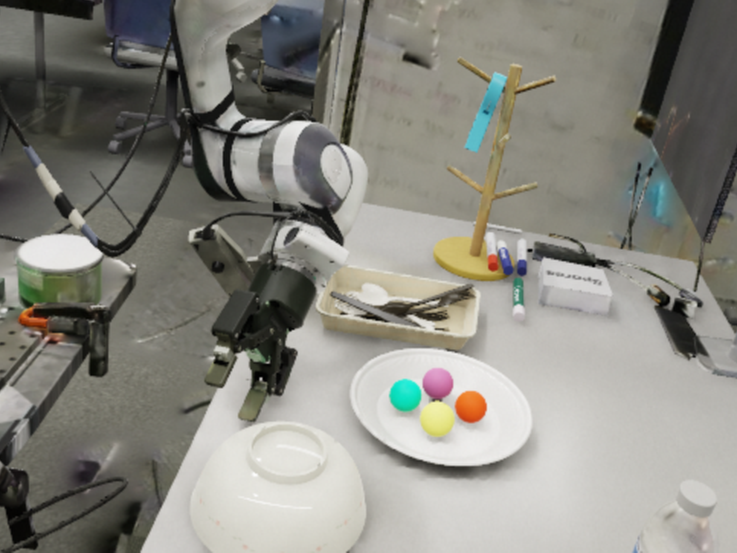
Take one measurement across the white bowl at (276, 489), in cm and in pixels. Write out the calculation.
Real span ≈ 16.3 cm
Edges: (195, 487), (362, 487)
Span in pixels = 362 − 195 = 167 px
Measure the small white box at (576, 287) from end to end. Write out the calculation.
Real span ≈ 12.2 cm
Edges: (538, 280), (613, 295)
Span in pixels = √((613 − 538)² + (295 − 280)²) = 76 px
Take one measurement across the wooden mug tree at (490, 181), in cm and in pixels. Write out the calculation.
Real span ≈ 32.1 cm
Edges: (461, 276), (520, 85)
Span in pixels = √((520 − 461)² + (276 − 85)²) = 200 px
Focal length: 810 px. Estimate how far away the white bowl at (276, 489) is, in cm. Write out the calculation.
Distance = focal length × real span ÷ span in pixels = 810 × 16.3 ÷ 167 = 79.1 cm
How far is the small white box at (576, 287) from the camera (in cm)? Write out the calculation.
Distance = focal length × real span ÷ span in pixels = 810 × 12.2 ÷ 76 = 130.0 cm
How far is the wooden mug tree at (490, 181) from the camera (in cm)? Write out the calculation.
Distance = focal length × real span ÷ span in pixels = 810 × 32.1 ÷ 200 = 130.0 cm
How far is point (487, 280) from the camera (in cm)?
134.3
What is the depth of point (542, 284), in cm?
129.9
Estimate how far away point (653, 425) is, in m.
1.055
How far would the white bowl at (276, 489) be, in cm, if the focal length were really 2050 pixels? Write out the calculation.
Distance = focal length × real span ÷ span in pixels = 2050 × 16.3 ÷ 167 = 200.1 cm
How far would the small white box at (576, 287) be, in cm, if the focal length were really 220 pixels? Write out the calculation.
Distance = focal length × real span ÷ span in pixels = 220 × 12.2 ÷ 76 = 35.3 cm
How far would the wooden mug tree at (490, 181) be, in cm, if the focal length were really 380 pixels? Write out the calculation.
Distance = focal length × real span ÷ span in pixels = 380 × 32.1 ÷ 200 = 61.0 cm
